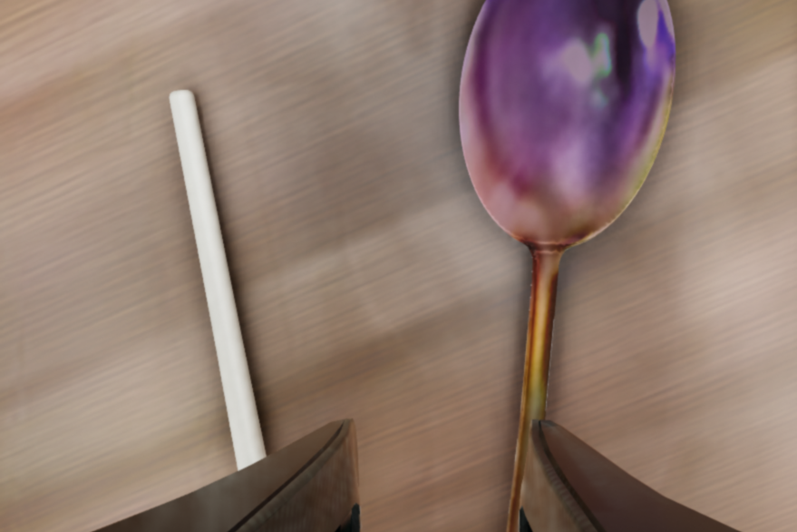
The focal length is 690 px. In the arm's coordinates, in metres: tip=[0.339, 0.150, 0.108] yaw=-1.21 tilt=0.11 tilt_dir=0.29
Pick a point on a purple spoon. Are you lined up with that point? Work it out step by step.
Purple spoon: pixel (534, 150)
Going straight down, the gripper lands at: (445, 339)
Gap right in the picture ≈ 0.017 m
Gap up in the picture ≈ 0.040 m
Picture right, in the arm's axes = (cos(yaw), sin(yaw)) = (cos(-1.21), sin(-1.21)) = (0.353, -0.936)
Picture up, in the arm's axes = (-sin(yaw), cos(yaw)) = (0.936, 0.353)
Move = gap right · picture right + gap up · picture up = 0.017 · (0.353, -0.936) + 0.040 · (0.936, 0.353) = (0.043, -0.002) m
New position = tip + move = (0.339, 0.150) + (0.043, -0.002) = (0.382, 0.148) m
Length of the move = √(0.043² + (-0.002)²) = 0.043 m
Lined up (within 0.02 m)? 0.043 ≥ 0.02, so no
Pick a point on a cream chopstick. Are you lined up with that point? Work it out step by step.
Cream chopstick: pixel (242, 442)
Going straight down, the gripper lands at: (445, 339)
Gap right in the picture ≈ -0.043 m
Gap up in the picture ≈ -0.021 m
Picture right, in the arm's axes = (cos(yaw), sin(yaw)) = (cos(-1.21), sin(-1.21)) = (0.353, -0.936)
Picture up, in the arm's axes = (-sin(yaw), cos(yaw)) = (0.936, 0.353)
Move = gap right · picture right + gap up · picture up = -0.043 · (0.353, -0.936) + (-0.021) · (0.936, 0.353) = (-0.035, 0.033) m
New position = tip + move = (0.339, 0.150) + (-0.035, 0.033) = (0.304, 0.183) m
Length of the move = √((-0.035)² + 0.033²) = 0.048 m
Lined up (within 0.02 m)? 0.048 ≥ 0.02, so no
